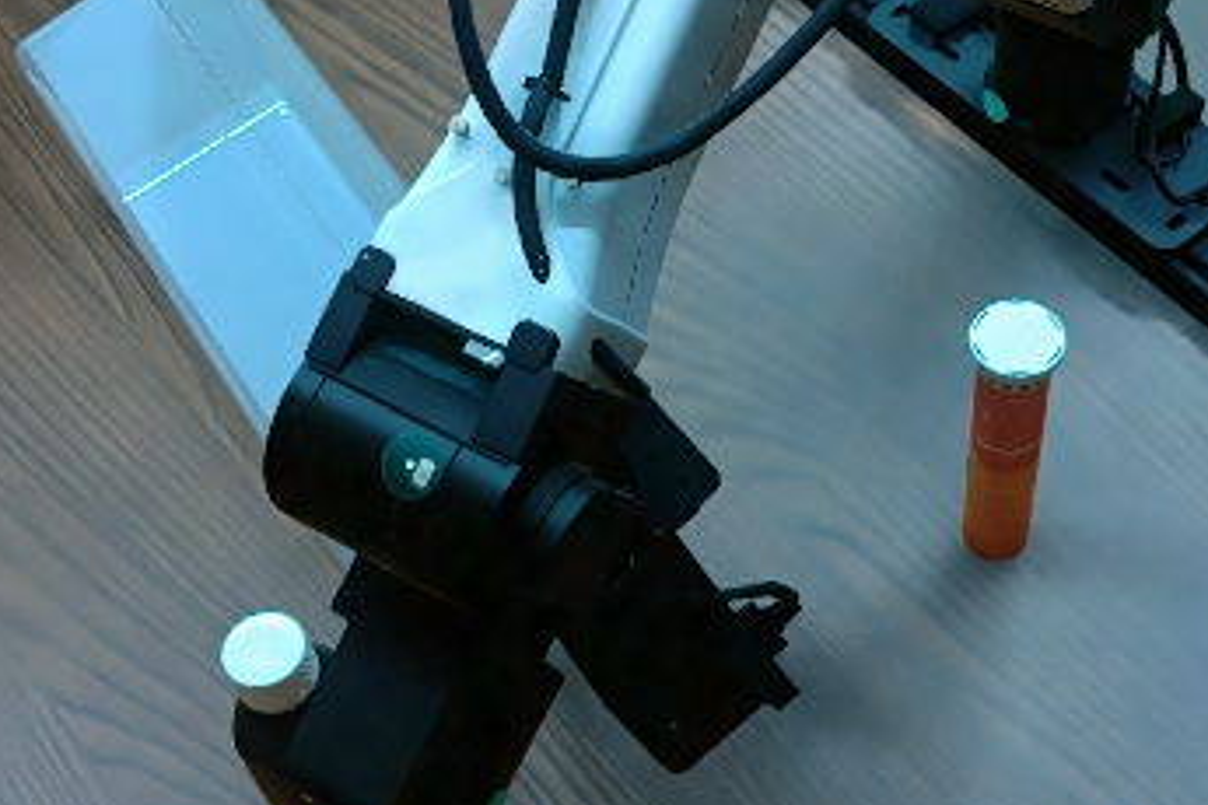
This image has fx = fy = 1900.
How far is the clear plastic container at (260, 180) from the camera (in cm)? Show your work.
Real size ~ 10.1 cm
Edges: (133, 244), (336, 93)
Size in the image = sqrt((336 - 133)**2 + (244 - 93)**2) = 253 px
Distance from the camera = focal length * real size / size in the image = 1900 * 10.1 / 253 = 75.8 cm
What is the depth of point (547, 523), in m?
0.46
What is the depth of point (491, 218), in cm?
46.2
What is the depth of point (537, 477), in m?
0.46
